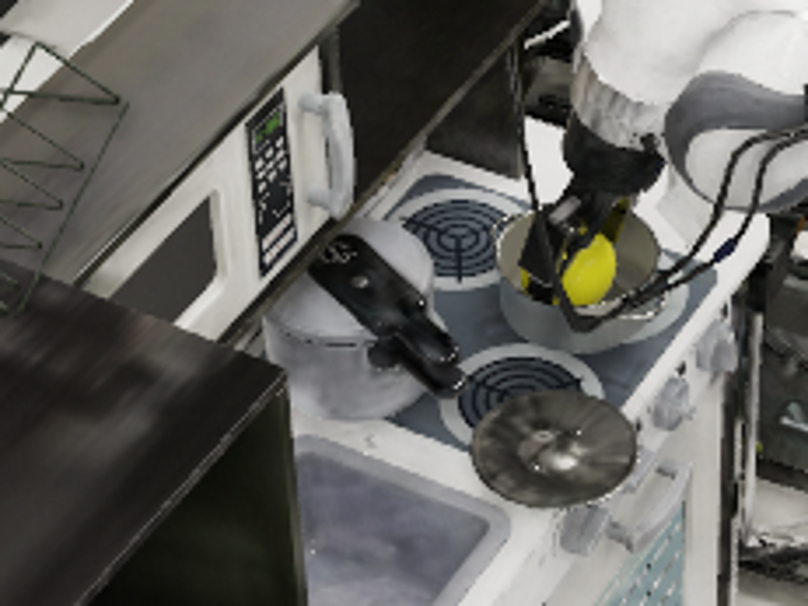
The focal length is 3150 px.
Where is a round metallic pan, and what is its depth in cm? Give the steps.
Pixel: (508, 457)
Endpoints: (468, 450), (640, 450)
Size in the image = 640 - 468 = 172 px
Actual size: about 12.0 cm
Distance = focal length * actual size / size in the image = 3150 * 12.0 / 172 = 219.8 cm
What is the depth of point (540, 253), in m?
2.208
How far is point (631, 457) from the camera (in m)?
2.192
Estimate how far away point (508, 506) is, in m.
2.176
